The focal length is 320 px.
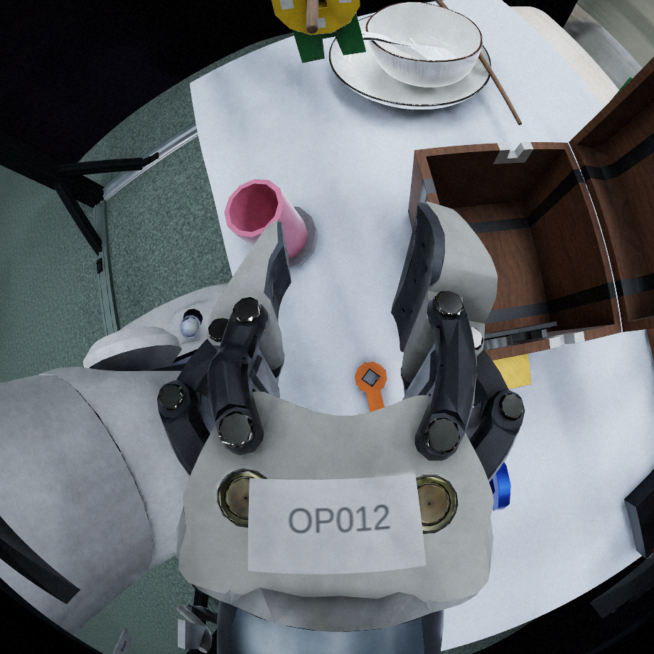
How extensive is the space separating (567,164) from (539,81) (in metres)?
0.226

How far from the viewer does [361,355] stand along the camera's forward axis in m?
0.275

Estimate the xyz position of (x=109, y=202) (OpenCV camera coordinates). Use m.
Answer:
(-0.979, -0.553, 1.160)

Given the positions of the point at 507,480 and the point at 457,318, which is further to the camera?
the point at 507,480

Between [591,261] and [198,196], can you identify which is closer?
[591,261]

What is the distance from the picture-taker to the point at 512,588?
225mm

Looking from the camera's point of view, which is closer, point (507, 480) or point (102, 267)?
point (507, 480)

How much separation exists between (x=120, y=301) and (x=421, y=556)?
1.346 m

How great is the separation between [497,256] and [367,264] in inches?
4.57

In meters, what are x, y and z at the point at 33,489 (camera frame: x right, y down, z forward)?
(-0.178, 0.101, 0.122)

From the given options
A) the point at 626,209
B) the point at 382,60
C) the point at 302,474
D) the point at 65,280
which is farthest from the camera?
the point at 65,280

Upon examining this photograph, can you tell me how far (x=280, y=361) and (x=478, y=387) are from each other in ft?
0.211

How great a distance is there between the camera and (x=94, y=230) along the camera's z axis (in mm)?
1086

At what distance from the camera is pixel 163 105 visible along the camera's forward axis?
1151mm

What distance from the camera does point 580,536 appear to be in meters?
0.216

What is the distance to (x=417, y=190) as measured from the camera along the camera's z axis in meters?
0.200

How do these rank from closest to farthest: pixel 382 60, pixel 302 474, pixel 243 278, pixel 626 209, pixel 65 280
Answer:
pixel 302 474, pixel 243 278, pixel 626 209, pixel 382 60, pixel 65 280

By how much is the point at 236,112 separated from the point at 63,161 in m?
1.700

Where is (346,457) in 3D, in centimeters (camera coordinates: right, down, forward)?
(0.4, 2.8, 6.6)

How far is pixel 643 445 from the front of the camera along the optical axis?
8.26 inches

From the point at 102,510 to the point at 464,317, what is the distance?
245mm

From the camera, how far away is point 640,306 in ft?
0.454

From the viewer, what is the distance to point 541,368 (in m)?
0.243
